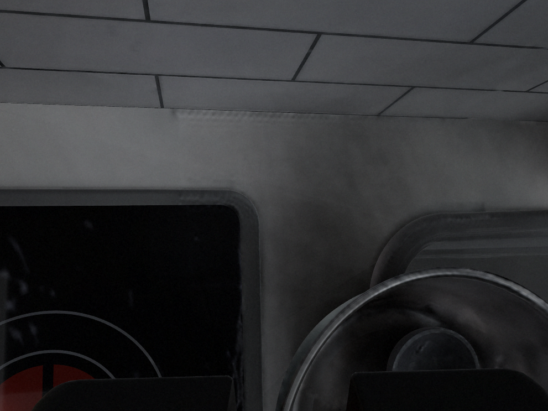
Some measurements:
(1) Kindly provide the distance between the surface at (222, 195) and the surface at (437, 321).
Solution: 0.106 meters.
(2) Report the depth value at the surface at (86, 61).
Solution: 0.153 meters.
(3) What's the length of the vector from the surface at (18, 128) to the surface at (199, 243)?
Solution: 0.087 meters.
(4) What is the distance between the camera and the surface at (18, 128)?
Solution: 0.188 meters.
